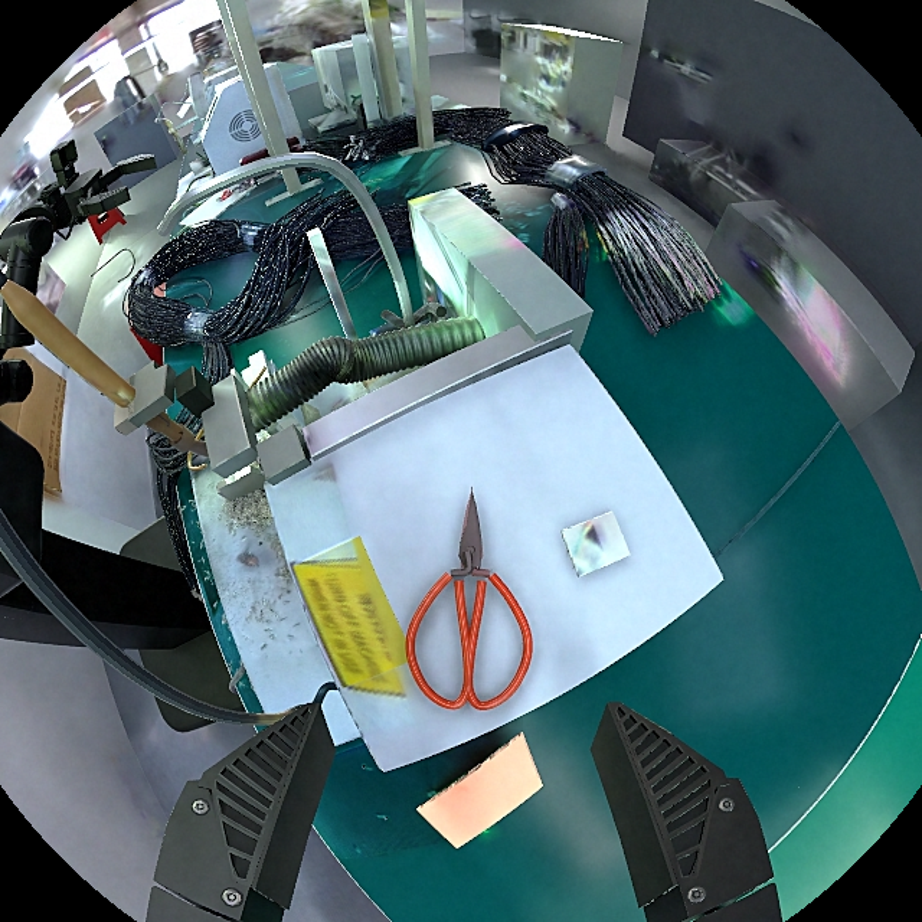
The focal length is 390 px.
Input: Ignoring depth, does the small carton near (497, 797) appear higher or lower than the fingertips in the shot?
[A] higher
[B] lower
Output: B
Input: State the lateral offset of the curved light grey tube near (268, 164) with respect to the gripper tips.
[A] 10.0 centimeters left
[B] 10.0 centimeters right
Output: A
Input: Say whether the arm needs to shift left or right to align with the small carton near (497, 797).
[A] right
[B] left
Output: A
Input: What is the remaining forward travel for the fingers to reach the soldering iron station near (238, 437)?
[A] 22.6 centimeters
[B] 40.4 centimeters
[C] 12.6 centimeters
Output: C
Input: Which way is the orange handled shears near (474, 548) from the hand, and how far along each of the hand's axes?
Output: 0.6 centimeters right, 1.8 centimeters up, 9.2 centimeters forward.
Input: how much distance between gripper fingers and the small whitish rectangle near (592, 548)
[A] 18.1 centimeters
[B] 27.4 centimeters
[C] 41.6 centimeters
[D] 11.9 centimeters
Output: D
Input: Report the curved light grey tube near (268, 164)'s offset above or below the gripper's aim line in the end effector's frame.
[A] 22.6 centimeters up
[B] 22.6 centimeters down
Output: A
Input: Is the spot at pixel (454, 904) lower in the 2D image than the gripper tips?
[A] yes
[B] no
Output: A
